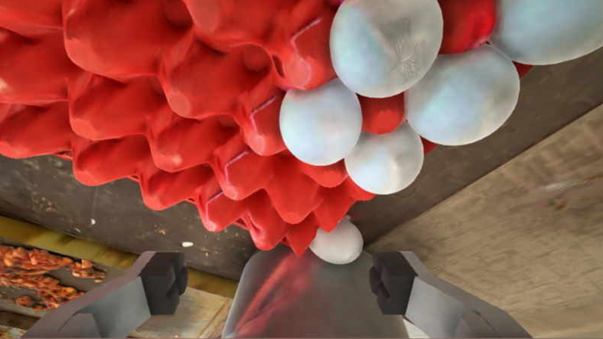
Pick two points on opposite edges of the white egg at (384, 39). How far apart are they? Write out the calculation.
Real size ≈ 4.2 cm
Edge pixels: (329, 39), (441, 39)
Size in the image = 441 - 329 = 112 px
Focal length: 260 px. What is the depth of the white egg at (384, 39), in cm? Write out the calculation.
Distance = focal length × real size / size in the image = 260 × 4.2 / 112 = 9.8 cm
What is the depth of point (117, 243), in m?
0.328
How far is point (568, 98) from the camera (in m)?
0.161
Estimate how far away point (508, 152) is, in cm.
19.1
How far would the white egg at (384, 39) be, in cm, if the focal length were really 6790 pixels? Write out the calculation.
Distance = focal length × real size / size in the image = 6790 × 4.2 / 112 = 254.6 cm
